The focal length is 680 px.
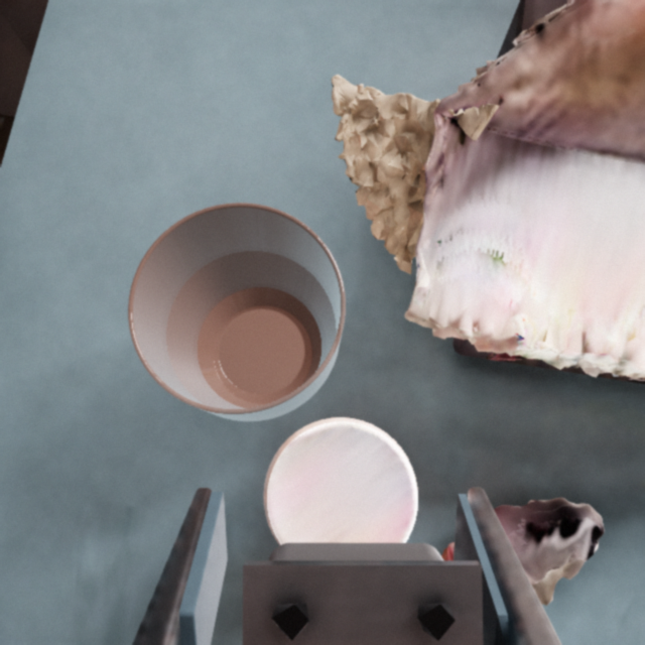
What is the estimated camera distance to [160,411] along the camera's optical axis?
0.285 meters

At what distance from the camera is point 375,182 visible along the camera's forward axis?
0.756 feet

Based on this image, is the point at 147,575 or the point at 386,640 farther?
the point at 147,575

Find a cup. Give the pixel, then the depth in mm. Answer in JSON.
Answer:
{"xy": [255, 297], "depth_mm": 284}

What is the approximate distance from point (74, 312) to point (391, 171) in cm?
15.4

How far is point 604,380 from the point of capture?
28.6 centimetres

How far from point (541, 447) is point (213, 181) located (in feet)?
0.598

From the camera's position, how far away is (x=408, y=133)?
0.223m

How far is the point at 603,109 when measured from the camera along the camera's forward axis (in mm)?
203

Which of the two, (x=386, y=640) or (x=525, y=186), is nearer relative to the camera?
(x=386, y=640)

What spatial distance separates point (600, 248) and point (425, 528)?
0.132 meters

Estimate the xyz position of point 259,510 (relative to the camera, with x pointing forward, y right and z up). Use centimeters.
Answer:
(27.6, -2.5, -7.6)

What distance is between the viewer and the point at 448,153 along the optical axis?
21.2 centimetres

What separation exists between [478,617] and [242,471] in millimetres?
210

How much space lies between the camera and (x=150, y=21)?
0.326 metres

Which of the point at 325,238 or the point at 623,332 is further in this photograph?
the point at 325,238

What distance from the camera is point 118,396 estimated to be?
0.940 feet

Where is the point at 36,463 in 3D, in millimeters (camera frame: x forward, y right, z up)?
(281, -117, -58)
